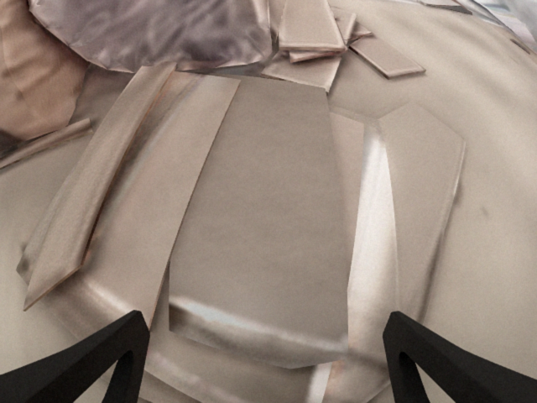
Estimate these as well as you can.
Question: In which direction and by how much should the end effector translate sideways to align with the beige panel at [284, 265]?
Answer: Just about 8 millimeters right.

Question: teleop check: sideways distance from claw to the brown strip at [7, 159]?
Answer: Maybe 269 millimeters left.

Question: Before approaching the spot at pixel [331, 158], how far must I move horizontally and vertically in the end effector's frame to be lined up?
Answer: Move 38 millimeters right and 40 millimeters up.

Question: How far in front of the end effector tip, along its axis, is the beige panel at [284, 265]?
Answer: 38 millimeters.

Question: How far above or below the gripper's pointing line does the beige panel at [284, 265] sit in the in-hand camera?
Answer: Roughly 1 millimeter up.

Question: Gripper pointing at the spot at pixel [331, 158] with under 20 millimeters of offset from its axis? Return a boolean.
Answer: False

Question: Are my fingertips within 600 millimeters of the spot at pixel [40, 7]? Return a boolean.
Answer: True

